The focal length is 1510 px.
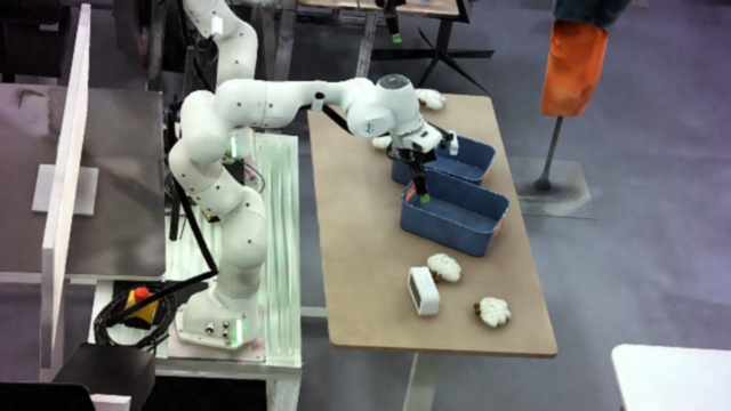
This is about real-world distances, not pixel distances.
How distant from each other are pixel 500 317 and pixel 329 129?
3.096 feet

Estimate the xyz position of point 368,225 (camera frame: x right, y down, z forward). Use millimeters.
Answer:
(8, 56, 4243)

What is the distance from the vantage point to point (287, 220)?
14.575 feet

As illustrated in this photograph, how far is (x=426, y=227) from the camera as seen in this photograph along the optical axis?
4.204 m

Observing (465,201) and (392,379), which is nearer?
(465,201)

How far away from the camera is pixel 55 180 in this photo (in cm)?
361.6

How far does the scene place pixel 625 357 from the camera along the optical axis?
3.971 meters

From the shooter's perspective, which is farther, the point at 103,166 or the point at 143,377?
the point at 103,166

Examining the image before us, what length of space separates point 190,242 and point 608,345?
175.0 cm

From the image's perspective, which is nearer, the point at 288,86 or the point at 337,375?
the point at 288,86

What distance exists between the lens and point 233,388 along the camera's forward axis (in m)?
4.372

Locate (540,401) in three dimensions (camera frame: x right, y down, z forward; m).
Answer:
(0.588, 0.657, 5.059)

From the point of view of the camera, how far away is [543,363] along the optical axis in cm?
521.1

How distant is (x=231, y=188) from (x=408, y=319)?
0.609m

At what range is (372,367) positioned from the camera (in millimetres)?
5082

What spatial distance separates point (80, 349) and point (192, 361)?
32.2cm

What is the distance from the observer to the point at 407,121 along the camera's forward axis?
3.648m
